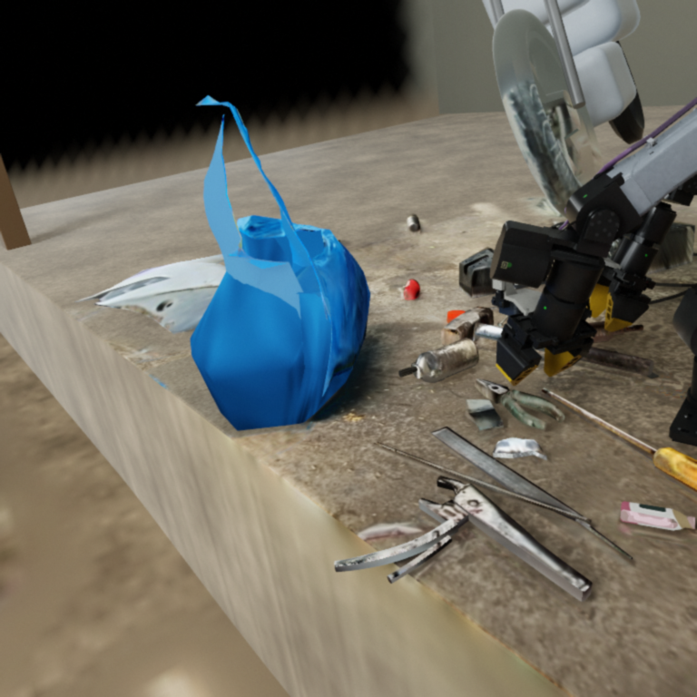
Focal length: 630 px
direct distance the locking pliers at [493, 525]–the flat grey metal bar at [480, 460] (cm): 14.2
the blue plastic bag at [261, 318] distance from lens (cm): 89.4
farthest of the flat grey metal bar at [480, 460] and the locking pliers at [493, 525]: flat grey metal bar
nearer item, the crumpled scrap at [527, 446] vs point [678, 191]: crumpled scrap at [527, 446]
